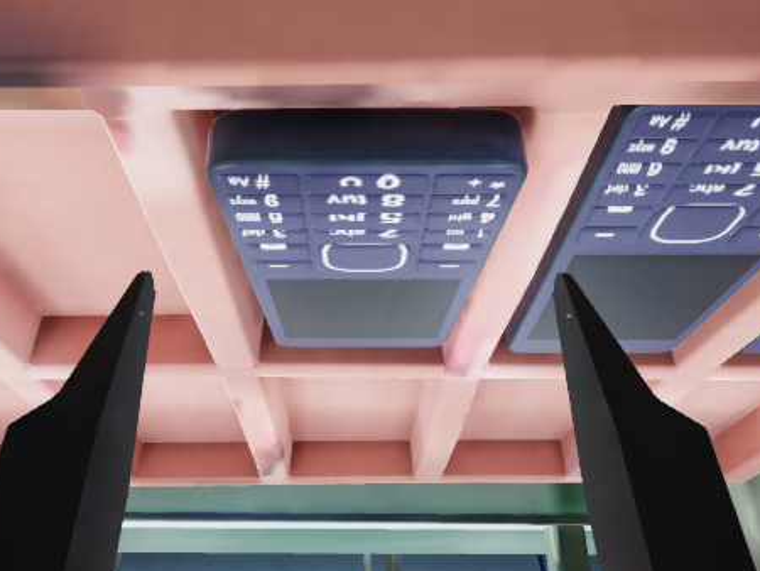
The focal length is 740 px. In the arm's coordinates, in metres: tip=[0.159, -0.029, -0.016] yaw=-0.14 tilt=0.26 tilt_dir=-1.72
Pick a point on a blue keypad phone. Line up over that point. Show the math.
Blue keypad phone: pixel (409, 195)
Where the gripper would land: (356, 221)
Gap right in the picture: about 0.009 m
Gap up in the picture: about 0.011 m
Picture right, in the arm's axes = (cos(yaw), sin(yaw)) = (cos(-0.14), sin(-0.14)) = (0.990, -0.140)
Picture up, in the arm's axes = (-sin(yaw), cos(yaw)) = (0.140, 0.990)
Move = gap right * picture right + gap up * picture up = 0.009 * (0.990, -0.140) + 0.011 * (0.140, 0.990) = (0.010, 0.010) m
Target = tip + move = (0.159, -0.029) + (0.010, 0.010) = (0.169, -0.019) m
Length of the move = sqrt(0.010^2 + 0.010^2) = 0.014 m
Lined up to begin with (within 0.02 m)? 0.014 < 0.02, so yes
